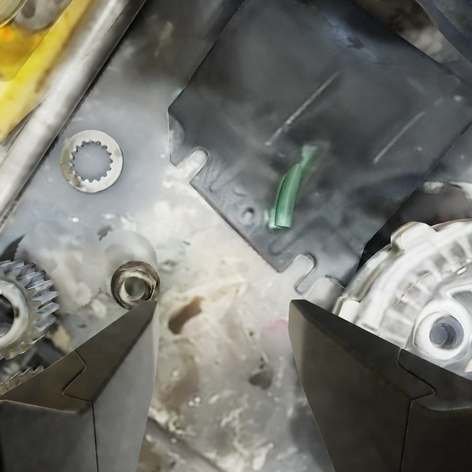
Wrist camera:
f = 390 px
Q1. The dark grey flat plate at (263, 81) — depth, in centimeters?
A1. Around 16.7 cm.

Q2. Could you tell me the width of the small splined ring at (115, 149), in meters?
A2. About 0.028 m.

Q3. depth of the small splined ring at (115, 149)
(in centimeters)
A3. Its depth is about 17.2 cm.

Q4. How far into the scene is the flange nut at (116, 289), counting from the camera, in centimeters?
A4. That's 16.5 cm.

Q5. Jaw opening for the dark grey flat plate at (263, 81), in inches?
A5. Around 4.2 in, I'd say.

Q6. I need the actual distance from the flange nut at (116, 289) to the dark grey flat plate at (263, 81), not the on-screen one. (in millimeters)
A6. Straight line: 108 mm.

